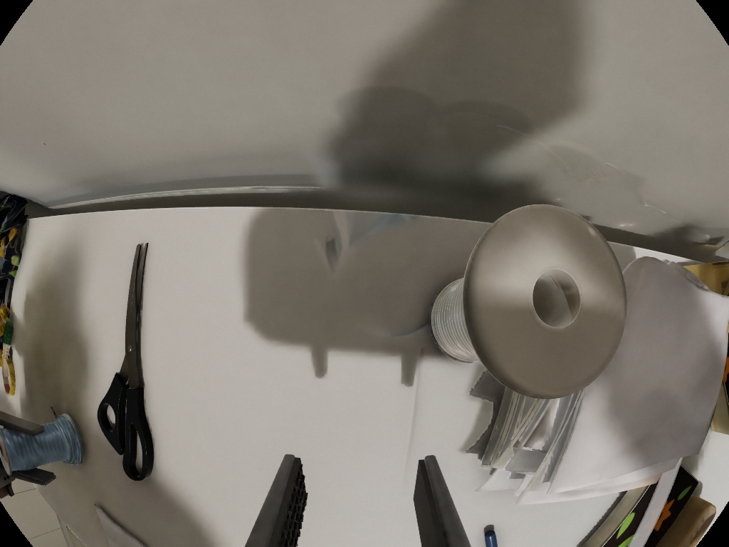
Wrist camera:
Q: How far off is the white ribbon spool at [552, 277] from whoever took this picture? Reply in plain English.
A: 7.5 cm from the camera.
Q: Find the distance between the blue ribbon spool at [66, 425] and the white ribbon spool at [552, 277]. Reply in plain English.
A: Around 43.7 cm, point to point.
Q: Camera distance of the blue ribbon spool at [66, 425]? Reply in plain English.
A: Approximately 17.7 cm.
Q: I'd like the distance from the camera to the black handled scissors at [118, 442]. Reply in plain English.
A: About 17.0 cm from the camera.
